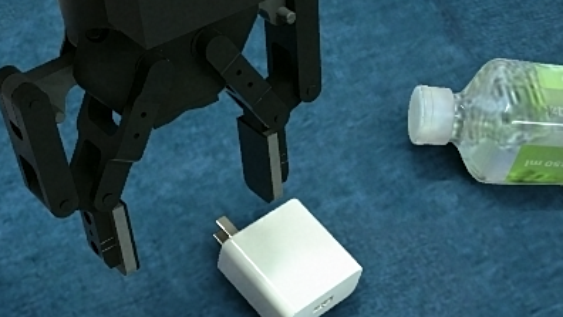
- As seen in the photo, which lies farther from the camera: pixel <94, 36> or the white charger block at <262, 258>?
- The white charger block at <262, 258> is farther.
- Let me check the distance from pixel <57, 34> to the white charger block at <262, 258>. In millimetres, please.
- 193 millimeters or so.
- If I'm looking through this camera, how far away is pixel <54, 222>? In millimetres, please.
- 599 millimeters.
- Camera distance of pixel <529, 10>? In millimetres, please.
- Its depth is about 743 millimeters.
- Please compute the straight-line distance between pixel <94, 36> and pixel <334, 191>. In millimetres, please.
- Roughly 226 millimeters.
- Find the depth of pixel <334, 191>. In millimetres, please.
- About 637 millimeters from the camera.
